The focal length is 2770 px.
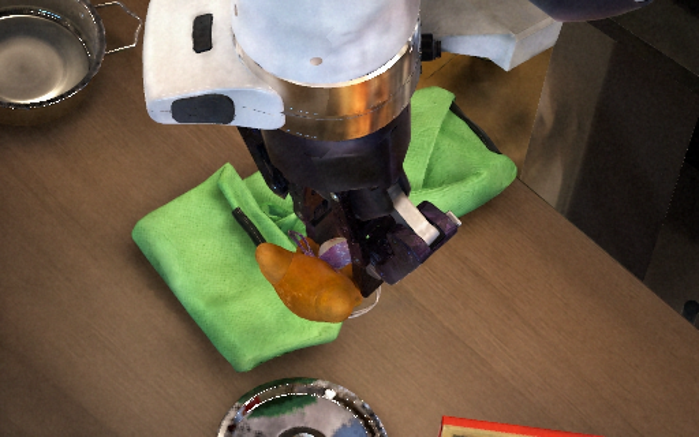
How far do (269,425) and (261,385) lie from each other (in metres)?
0.03

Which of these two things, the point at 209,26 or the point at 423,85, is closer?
the point at 209,26

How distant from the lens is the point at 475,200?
5.340ft

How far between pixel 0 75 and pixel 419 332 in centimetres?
29.9

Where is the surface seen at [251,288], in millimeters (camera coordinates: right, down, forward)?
(-55, 40, 1571)

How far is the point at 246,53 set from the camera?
1.26m

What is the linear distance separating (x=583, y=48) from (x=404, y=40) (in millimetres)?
655

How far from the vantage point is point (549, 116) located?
199.9 cm

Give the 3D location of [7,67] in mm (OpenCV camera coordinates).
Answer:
(-205, -90, 1660)

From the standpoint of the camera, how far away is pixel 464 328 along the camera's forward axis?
1594mm

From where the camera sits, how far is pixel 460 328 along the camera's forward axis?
1.59 metres

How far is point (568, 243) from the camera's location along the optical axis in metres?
1.63

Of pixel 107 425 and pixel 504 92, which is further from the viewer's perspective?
pixel 504 92

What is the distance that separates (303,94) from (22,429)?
36.4 centimetres

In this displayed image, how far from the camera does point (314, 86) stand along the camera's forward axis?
4.097 ft

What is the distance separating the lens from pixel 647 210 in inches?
75.97

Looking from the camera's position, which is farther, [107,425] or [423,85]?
[423,85]
